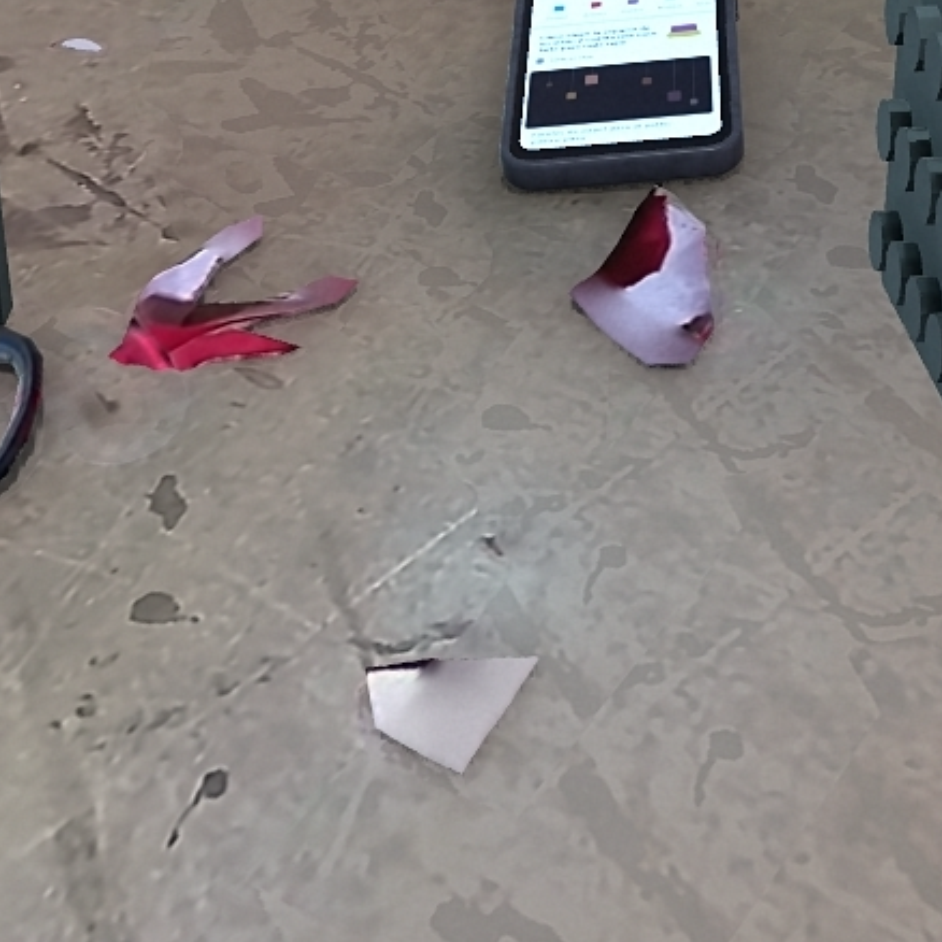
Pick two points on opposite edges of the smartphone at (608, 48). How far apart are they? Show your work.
Real span ≈ 8.1 cm
Edge pixels: (509, 55), (737, 40)
Span in pixels = √((737 − 509)² + (55 − 40)²) = 228 px
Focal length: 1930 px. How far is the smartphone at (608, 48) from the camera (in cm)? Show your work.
Depth = focal length × real span / span in pixels = 1930 × 8.1 / 228 = 68.6 cm
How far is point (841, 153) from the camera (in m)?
0.635
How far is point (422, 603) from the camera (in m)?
0.513
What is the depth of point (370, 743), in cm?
47.9
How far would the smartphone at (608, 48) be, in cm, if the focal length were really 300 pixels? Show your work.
Depth = focal length × real span / span in pixels = 300 × 8.1 / 228 = 10.7 cm
